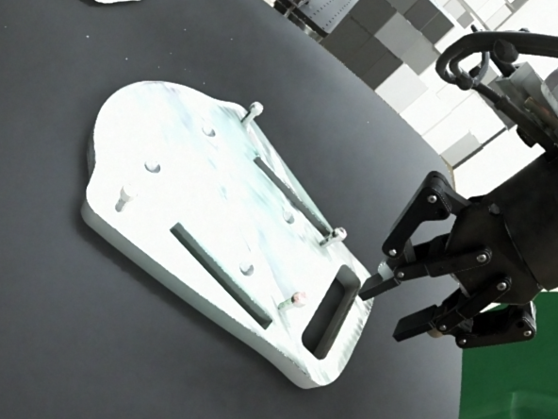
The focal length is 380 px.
Between the whitish plate at (187, 210) and the spot at (332, 208), the lens is nearest to the whitish plate at (187, 210).
The spot at (20, 98) sits 23.6 cm from the camera.
Between the spot at (114, 350) and the spot at (23, 44), the more distant from the lens is the spot at (23, 44).
Between the spot at (231, 137) and the spot at (295, 393), the one more in the foreground is the spot at (295, 393).
The spot at (92, 83) is at a depth of 28.6 cm.
Taking depth into account, the spot at (231, 137) and the whitish plate at (187, 210) are 9.3 cm apart.
